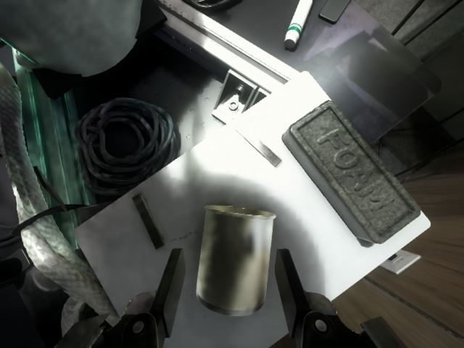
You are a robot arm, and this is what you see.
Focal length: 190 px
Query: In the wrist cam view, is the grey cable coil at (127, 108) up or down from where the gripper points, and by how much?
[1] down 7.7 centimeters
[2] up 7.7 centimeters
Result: 2
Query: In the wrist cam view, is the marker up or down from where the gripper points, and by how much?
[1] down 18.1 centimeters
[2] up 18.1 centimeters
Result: 2
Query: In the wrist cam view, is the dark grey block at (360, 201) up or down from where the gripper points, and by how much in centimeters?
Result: Up 1.0 centimeters.
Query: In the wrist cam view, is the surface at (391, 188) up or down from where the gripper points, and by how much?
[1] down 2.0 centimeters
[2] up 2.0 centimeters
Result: 2
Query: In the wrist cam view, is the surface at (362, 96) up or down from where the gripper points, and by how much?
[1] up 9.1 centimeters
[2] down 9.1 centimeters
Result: 1
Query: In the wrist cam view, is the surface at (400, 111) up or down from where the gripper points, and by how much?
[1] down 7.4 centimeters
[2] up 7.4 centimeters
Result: 2
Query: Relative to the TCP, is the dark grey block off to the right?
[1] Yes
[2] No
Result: 1
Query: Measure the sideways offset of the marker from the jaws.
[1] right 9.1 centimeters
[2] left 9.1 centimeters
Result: 1
